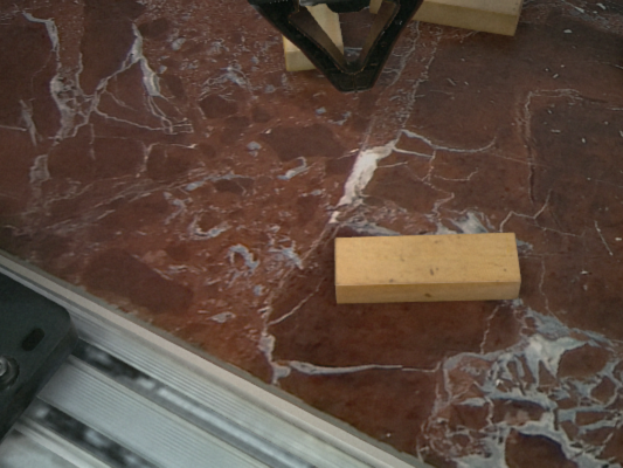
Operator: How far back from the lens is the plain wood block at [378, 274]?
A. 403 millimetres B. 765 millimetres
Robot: A
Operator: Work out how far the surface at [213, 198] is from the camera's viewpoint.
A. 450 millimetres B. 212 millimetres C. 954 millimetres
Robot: A
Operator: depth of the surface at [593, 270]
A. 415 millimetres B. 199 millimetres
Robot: A
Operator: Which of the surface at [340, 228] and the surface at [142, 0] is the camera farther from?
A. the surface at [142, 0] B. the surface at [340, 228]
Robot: A
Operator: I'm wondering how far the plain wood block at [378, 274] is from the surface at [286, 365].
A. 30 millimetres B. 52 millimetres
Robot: B
